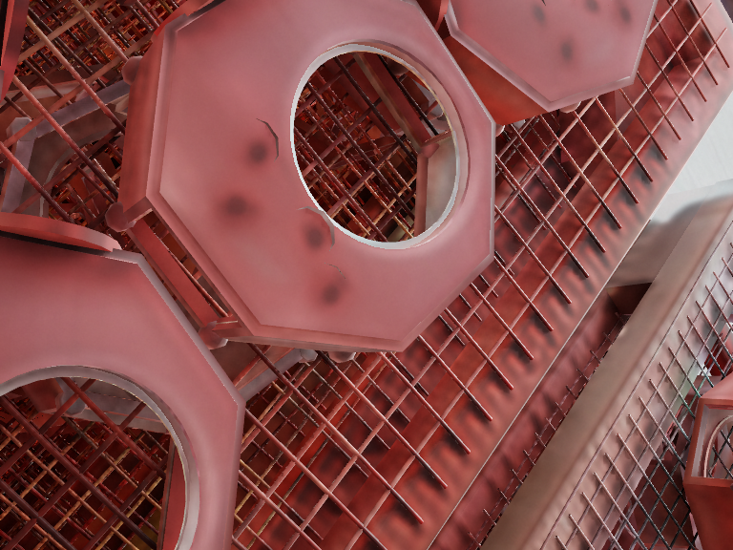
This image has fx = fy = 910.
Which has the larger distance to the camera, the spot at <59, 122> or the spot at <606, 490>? the spot at <606, 490>
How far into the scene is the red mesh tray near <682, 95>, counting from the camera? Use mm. about 432 millimeters
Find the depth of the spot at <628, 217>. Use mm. about 397 millimeters
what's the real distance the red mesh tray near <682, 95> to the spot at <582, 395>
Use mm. about 163 millimeters
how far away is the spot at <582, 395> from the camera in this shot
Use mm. about 486 millimeters
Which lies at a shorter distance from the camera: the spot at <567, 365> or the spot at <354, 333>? the spot at <354, 333>
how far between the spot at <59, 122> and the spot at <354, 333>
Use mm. about 115 millimeters
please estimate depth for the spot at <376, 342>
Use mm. about 269 millimeters
